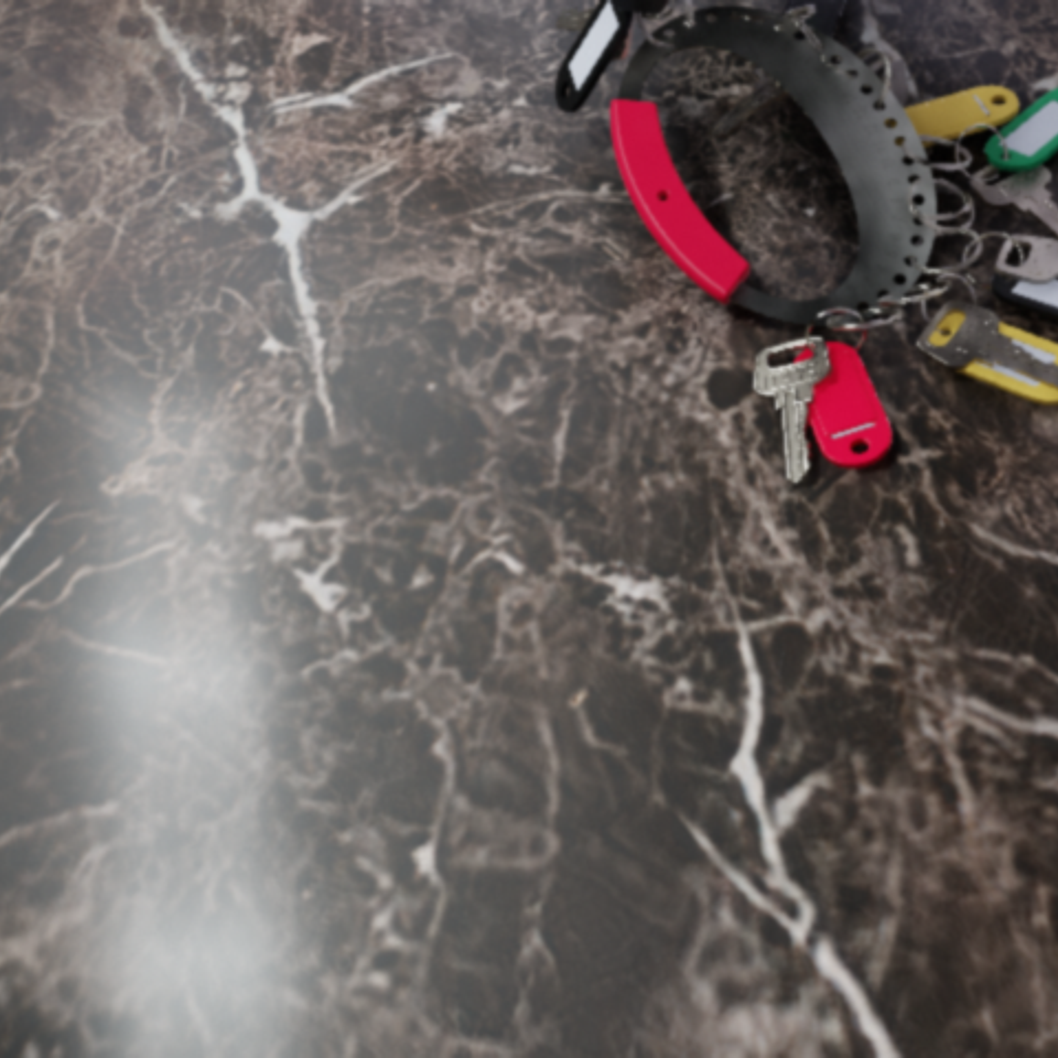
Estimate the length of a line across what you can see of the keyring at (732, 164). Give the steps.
True size ≈ 10.1 cm
Endpoints: (617, 160), (930, 171)
Size in the image = √((930 − 617)² + (171 − 160)²) = 313 px
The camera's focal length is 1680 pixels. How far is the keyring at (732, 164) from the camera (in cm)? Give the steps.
Distance from the camera = focal length × true size / size in the image = 1680 × 10.1 / 313 = 54.2 cm
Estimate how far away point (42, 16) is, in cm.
68.4
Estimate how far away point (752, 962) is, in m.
0.400
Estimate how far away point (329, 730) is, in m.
0.456
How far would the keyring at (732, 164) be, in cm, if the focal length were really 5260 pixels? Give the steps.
Distance from the camera = focal length × true size / size in the image = 5260 × 10.1 / 313 = 169.7 cm
